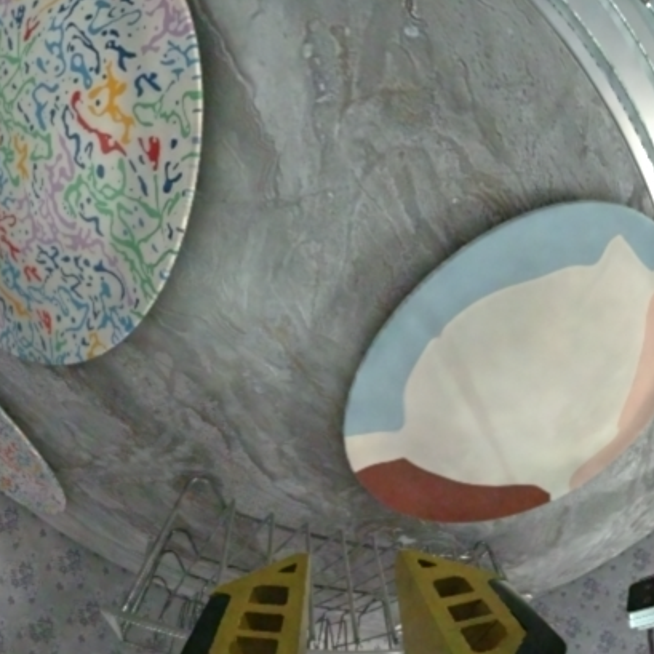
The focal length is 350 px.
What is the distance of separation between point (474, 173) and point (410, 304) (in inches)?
2.44

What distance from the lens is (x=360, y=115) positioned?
0.384 feet

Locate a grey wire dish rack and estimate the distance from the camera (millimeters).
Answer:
(147, 622), 99 millimeters

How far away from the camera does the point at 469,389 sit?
0.176 m

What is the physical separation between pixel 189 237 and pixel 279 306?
51mm

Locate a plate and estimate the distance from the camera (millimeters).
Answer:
(502,365), 168 millimeters

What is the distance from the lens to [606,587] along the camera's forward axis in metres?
0.399

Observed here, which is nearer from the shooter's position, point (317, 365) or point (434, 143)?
point (434, 143)

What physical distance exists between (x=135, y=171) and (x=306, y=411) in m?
0.148

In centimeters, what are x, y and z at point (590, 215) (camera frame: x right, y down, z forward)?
(12.0, -4.9, 12.3)

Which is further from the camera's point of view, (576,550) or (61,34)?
(576,550)

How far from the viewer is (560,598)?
0.460 meters

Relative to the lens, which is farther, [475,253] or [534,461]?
[534,461]

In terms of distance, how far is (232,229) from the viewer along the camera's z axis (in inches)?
5.56

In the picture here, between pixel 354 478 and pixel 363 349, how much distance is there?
10.6 cm

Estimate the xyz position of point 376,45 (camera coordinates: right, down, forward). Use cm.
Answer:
(1.9, -10.5, 10.2)

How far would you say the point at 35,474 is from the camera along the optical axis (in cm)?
25.8

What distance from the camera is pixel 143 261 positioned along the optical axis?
0.139m

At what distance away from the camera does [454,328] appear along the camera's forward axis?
15.9 centimetres
